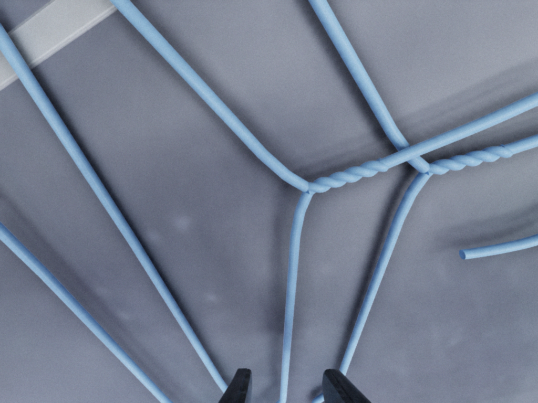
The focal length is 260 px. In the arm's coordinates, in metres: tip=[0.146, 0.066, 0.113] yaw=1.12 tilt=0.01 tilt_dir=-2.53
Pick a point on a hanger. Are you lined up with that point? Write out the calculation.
Hanger: pixel (138, 18)
Going straight down, the gripper lands at: (286, 330)
Error right in the image ~ -0.040 m
Error up in the image ~ 0.117 m
Image right, in the arm's axes = (cos(yaw), sin(yaw)) = (cos(1.12), sin(1.12)) = (0.436, 0.900)
Image up, in the arm's axes = (-sin(yaw), cos(yaw)) = (-0.900, 0.436)
Move = error right * image right + error up * image up = -0.040 * (0.436, 0.900) + 0.117 * (-0.900, 0.436) = (-0.123, 0.015) m
New position = tip + move = (0.146, 0.066) + (-0.123, 0.015) = (0.023, 0.081) m
Distance to move = sqrt((-0.123)**2 + 0.015**2) = 0.124 m
Lined up (within 0.02 m)? 0.124 >= 0.02, so no
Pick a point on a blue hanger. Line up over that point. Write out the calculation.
Blue hanger: pixel (34, 90)
Going straight down, the gripper lands at: (286, 330)
Error right in the image ~ -0.079 m
Error up in the image ~ 0.099 m
Image right, in the arm's axes = (cos(yaw), sin(yaw)) = (cos(1.12), sin(1.12)) = (0.436, 0.900)
Image up, in the arm's axes = (-sin(yaw), cos(yaw)) = (-0.900, 0.436)
Move = error right * image right + error up * image up = -0.079 * (0.436, 0.900) + 0.099 * (-0.900, 0.436) = (-0.124, -0.028) m
New position = tip + move = (0.146, 0.066) + (-0.124, -0.028) = (0.022, 0.038) m
Distance to move = sqrt((-0.124)**2 + (-0.028)**2) = 0.127 m
Lined up already (within 0.02 m)? 0.127 >= 0.02, so no
